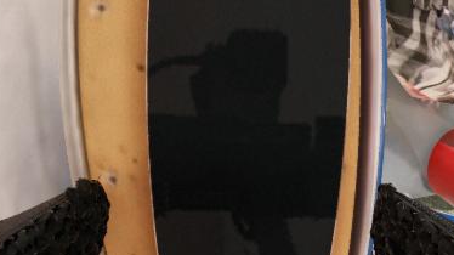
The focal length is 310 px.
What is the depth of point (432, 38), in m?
0.208
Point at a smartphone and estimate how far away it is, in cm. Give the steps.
Pixel: (233, 163)
Edges: (145, 92), (349, 92)
Size in pixels = 349 - 145 = 204 px
True size ≈ 7.3 cm
Distance = focal length · true size / size in pixels = 310 · 7.3 / 204 = 11.1 cm
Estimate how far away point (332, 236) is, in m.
0.117
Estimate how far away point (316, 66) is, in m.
0.108
